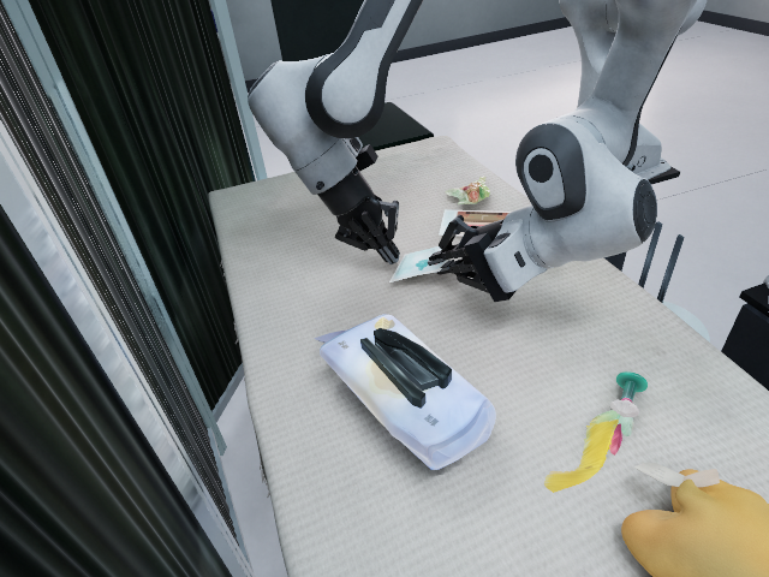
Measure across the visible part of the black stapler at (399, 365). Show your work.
Actual span ≈ 5.7 cm
Edges: (387, 377), (422, 346)
Span in the image = √((422 − 387)² + (377 − 346)²) = 47 px
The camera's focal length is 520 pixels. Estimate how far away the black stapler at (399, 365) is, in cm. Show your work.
Distance from the camera = focal length × actual span / span in the image = 520 × 5.7 / 47 = 63.1 cm
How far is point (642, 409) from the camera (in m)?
0.638
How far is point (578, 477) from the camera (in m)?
0.574
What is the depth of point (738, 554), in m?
0.431
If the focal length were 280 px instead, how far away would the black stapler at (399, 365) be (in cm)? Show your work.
Distance from the camera = focal length × actual span / span in the image = 280 × 5.7 / 47 = 34.0 cm
